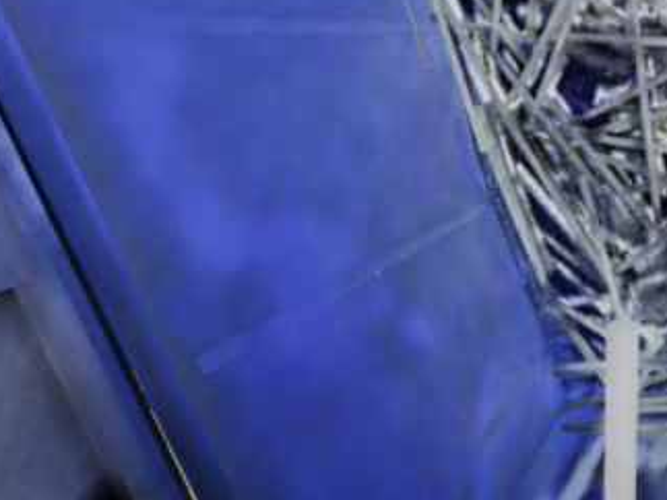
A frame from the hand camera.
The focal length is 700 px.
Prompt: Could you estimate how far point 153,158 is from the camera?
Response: It's 25.2 cm away.

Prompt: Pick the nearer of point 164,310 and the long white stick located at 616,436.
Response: The long white stick located at 616,436, it seems.

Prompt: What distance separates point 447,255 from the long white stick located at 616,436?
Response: The distance is about 29.3 cm.

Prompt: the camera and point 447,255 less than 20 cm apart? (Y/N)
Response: N

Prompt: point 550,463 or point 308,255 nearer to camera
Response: Pretty sure it's point 308,255.

